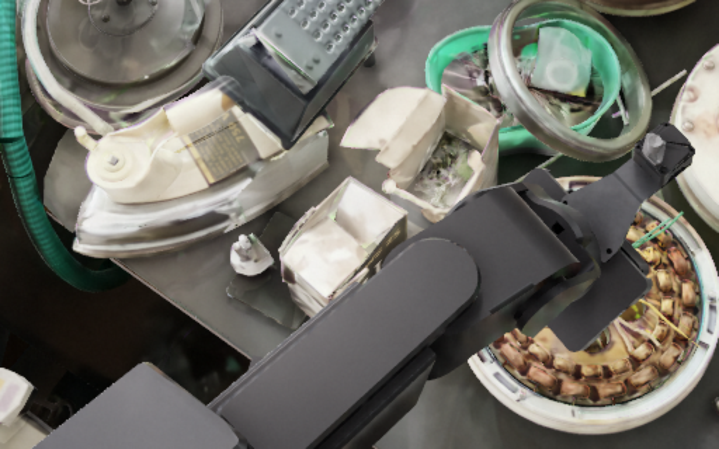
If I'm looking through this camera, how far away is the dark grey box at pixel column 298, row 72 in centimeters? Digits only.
76.5
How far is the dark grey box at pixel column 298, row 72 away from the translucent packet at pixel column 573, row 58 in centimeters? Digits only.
23.2
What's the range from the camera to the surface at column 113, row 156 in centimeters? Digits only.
79.0
